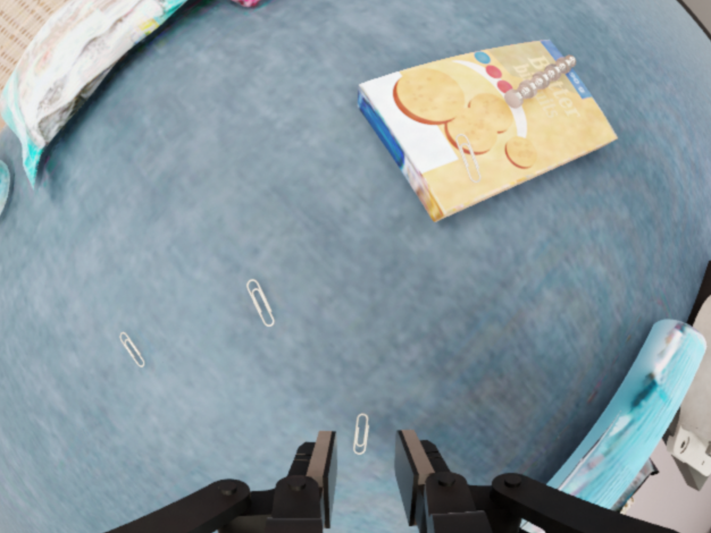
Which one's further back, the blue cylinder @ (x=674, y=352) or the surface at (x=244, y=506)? The blue cylinder @ (x=674, y=352).
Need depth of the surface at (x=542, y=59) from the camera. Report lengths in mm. 172 mm.
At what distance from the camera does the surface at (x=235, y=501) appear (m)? 0.064 m.
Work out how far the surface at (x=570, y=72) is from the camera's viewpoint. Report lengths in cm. 17.2 cm.
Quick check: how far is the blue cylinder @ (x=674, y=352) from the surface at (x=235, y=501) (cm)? 26.4 cm.
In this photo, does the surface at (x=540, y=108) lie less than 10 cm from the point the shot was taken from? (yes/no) No.
